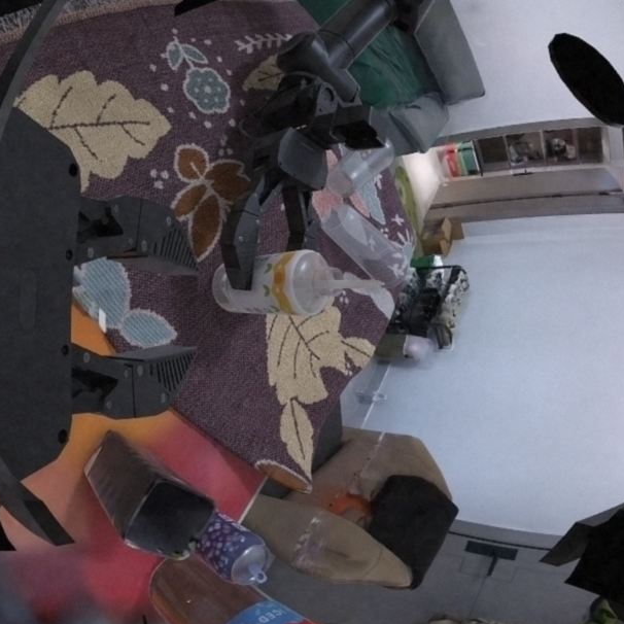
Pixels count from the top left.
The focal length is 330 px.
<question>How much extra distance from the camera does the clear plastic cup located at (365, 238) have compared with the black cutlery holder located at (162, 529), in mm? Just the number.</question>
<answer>299</answer>
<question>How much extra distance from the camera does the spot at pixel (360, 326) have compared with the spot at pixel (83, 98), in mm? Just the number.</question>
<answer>367</answer>
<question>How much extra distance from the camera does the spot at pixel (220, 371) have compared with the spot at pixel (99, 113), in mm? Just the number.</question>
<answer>130</answer>
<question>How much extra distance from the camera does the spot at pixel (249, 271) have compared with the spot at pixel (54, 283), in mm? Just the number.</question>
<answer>257</answer>
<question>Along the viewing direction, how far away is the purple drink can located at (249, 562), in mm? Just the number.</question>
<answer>271</answer>
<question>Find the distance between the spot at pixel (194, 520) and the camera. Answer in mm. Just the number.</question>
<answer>231</answer>
